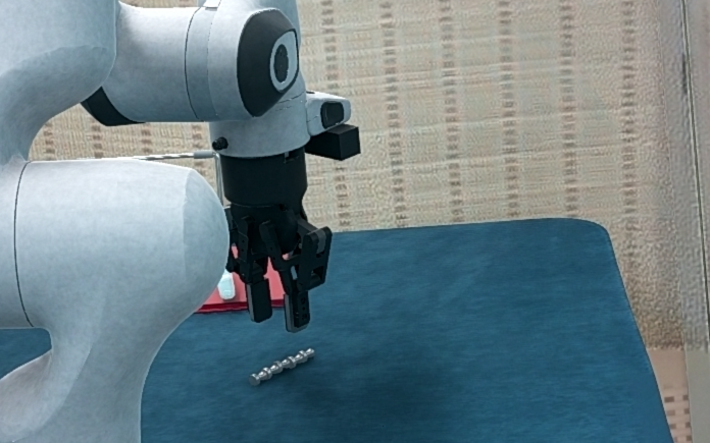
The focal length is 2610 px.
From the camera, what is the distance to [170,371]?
2.395 meters

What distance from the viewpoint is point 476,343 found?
240.9 centimetres

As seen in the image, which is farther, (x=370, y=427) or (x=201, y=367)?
(x=201, y=367)

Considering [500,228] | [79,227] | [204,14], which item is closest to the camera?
[79,227]

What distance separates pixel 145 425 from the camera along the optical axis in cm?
228.4

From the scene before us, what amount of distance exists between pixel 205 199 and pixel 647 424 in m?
0.661

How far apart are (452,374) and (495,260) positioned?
288 millimetres

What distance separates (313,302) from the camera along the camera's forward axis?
253.3cm

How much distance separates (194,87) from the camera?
2.146m

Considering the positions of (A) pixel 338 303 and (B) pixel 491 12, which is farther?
(B) pixel 491 12

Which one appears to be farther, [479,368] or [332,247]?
[332,247]

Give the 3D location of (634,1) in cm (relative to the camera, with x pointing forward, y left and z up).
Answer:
(284.8, -30.5, 24.1)

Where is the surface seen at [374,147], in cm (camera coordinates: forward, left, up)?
(285.9, -2.2, 8.2)

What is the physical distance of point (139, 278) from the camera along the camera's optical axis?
166.6cm

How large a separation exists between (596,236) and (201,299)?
1022mm

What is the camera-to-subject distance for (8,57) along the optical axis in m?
1.679

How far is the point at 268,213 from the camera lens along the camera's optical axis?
2.301 metres

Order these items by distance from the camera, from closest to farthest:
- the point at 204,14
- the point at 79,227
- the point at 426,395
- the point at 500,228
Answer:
1. the point at 79,227
2. the point at 204,14
3. the point at 426,395
4. the point at 500,228

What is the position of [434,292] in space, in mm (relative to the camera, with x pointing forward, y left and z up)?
(2538, -77, -69)

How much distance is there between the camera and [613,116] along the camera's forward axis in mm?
2883

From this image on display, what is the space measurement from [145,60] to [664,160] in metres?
0.916

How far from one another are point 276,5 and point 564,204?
773 millimetres

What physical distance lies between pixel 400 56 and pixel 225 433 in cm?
70.0
